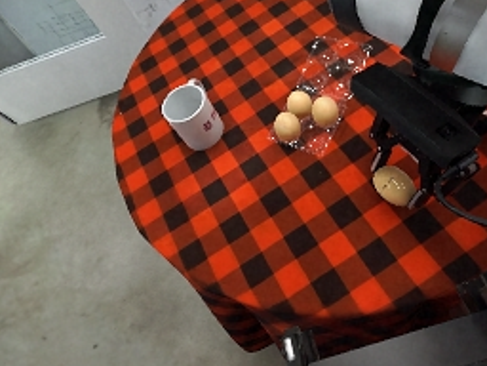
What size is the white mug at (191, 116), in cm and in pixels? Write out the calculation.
Actual span ~ 12.5 cm
Opposite edges: (176, 87), (208, 148)
Apparent span = sqrt((208 - 176)**2 + (148 - 87)**2) = 69 px
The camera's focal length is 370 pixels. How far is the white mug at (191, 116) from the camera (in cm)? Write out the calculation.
Depth = focal length * actual span / apparent span = 370 * 12.5 / 69 = 67.0 cm
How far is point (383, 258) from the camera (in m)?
0.53
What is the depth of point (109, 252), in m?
1.53
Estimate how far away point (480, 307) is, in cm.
39.3
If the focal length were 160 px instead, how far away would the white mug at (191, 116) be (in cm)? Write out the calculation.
Depth = focal length * actual span / apparent span = 160 * 12.5 / 69 = 29.0 cm
